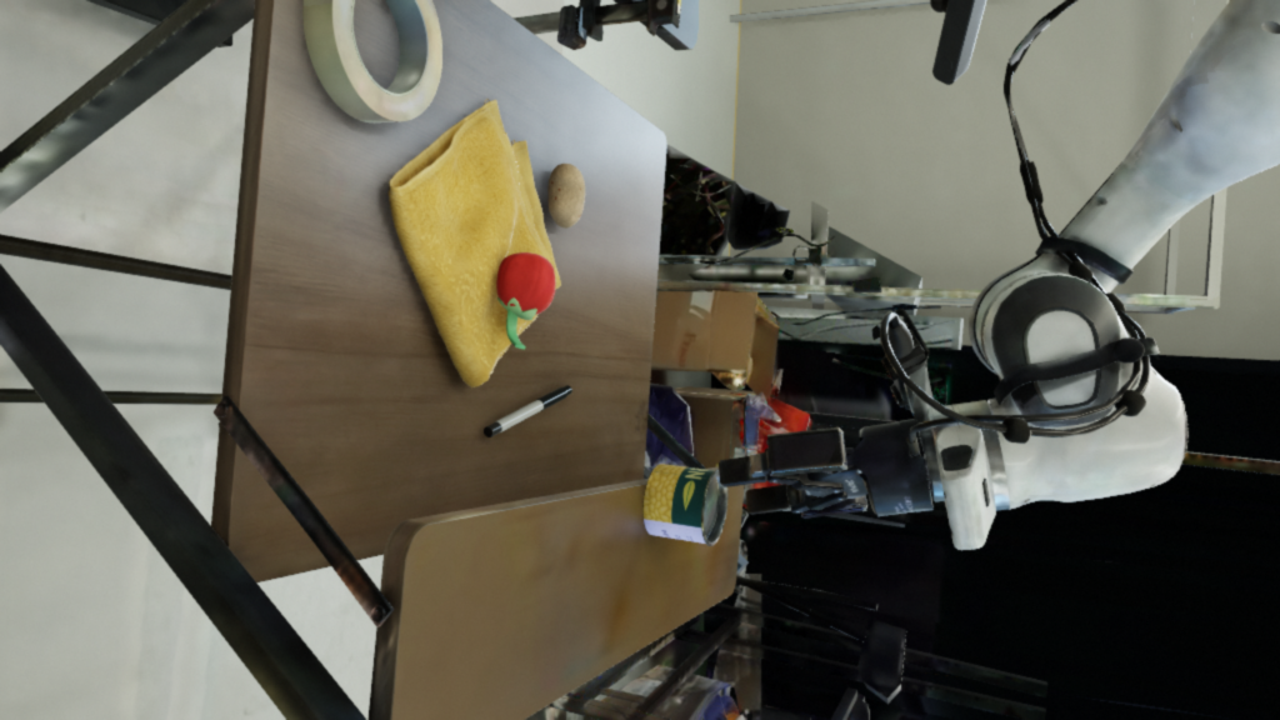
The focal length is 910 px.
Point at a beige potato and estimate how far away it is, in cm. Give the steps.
Pixel: (569, 196)
Opposite edges: (566, 164), (566, 228)
Apparent size = 228 - 164 = 64 px
True size ~ 6.0 cm
Depth = focal length * true size / apparent size = 910 * 6.0 / 64 = 85.3 cm
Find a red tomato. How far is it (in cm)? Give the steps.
Pixel: (525, 300)
Opposite edges: (499, 300), (552, 300)
Apparent size = 552 - 499 = 53 px
True size ~ 4.3 cm
Depth = focal length * true size / apparent size = 910 * 4.3 / 53 = 73.8 cm
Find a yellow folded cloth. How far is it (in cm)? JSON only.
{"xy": [473, 176], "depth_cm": 71.9}
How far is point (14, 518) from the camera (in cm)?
111.9
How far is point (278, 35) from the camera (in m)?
0.553
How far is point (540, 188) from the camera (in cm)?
85.0
